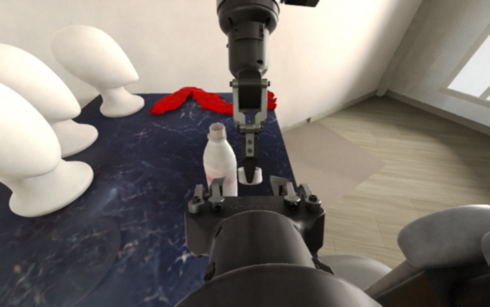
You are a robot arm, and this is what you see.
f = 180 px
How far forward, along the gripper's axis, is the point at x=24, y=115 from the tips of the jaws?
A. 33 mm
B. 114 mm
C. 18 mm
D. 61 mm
B
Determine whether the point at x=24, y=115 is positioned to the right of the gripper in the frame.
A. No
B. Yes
A
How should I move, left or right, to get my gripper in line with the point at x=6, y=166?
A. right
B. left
B
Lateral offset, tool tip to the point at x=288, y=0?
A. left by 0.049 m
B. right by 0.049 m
B
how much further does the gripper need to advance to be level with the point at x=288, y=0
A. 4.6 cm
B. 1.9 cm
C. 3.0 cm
B
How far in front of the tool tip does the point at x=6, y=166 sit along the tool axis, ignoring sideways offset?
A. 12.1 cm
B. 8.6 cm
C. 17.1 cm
B
